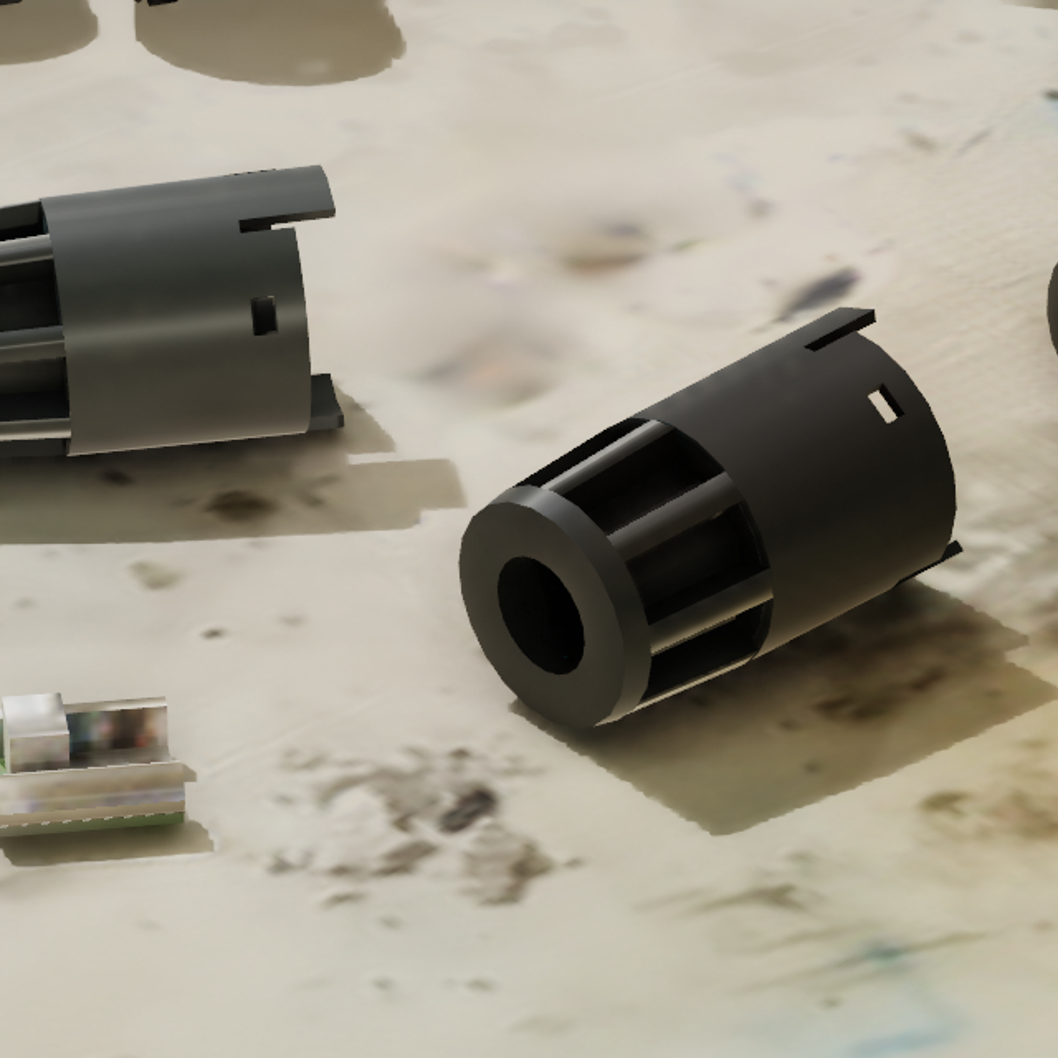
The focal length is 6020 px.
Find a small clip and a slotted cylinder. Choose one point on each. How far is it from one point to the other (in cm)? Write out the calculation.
Small clip: at (126, 744), depth ≈ 51.3 cm
Slotted cylinder: at (162, 283), depth ≈ 54.6 cm
Difference in the image plane ≈ 4.1 cm
Depth difference = 54.6 − 51.3 = 3.3 cm
Distance = √(difference in the image plane² + depth difference²) = √(4.1² + 3.3²) = 5.3 cm
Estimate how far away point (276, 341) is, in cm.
54.8
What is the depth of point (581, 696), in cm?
51.4
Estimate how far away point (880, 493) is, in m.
0.522
